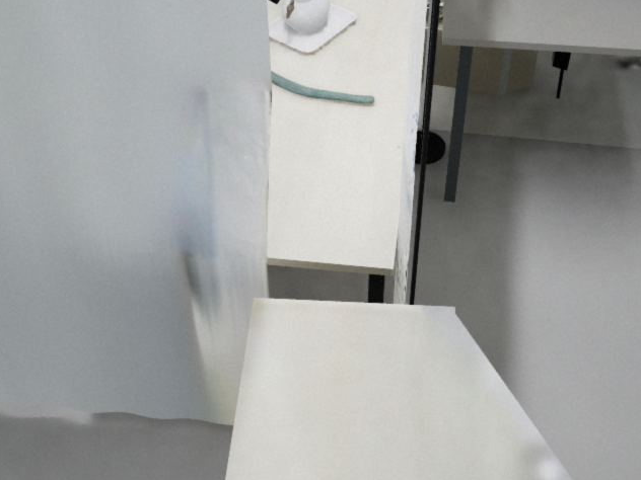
From where the picture was taken, the spot at pixel 589,398 is about 2.99 metres away.
Between the spot at pixel 506,93 and the plush snowman at 303,14, the nearer to the camera turns out to be the plush snowman at 303,14.
Along the camera's viewing axis, the spot at pixel 87,447 is 2.89 metres out.
The spot at pixel 500,173 is more remote from the camera than the spot at pixel 340,329 by 1.46 metres.
The depth of the green scarf at 309,92 is 2.82 metres.
From where the picture was taken, the spot at pixel 280,110 is about 2.79 metres away.
The range from the camera to the spot at pixel 578,414 is 2.95 metres.
